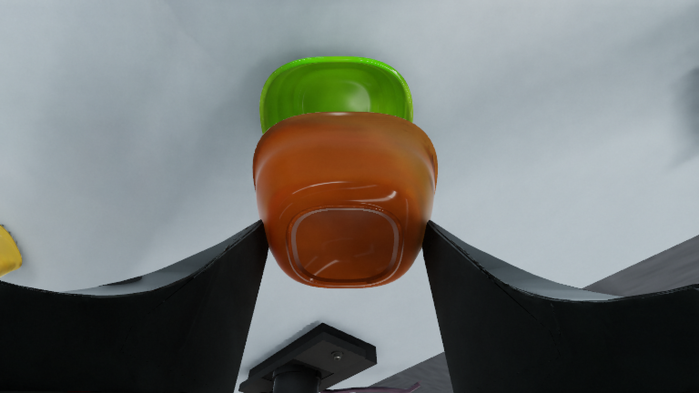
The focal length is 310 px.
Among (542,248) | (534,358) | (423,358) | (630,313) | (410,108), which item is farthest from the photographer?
(423,358)

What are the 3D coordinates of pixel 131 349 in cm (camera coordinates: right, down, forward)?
(-4.4, 3.1, 6.1)

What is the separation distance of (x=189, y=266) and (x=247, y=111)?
0.165 meters

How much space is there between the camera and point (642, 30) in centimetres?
19.9

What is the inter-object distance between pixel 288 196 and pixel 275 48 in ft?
0.425

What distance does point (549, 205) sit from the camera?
0.289 m

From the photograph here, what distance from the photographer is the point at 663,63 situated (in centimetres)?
21.2

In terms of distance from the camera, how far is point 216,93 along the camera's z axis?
22.0cm

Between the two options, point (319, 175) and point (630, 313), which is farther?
point (319, 175)

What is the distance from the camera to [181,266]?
0.294 feet

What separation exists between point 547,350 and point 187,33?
240 mm

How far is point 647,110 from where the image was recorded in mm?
233

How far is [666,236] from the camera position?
317 mm

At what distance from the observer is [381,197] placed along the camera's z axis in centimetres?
12.1

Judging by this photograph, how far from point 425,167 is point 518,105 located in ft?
0.475

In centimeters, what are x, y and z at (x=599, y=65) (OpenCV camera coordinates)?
(17.3, -9.1, 21.2)

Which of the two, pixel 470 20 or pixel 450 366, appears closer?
pixel 450 366
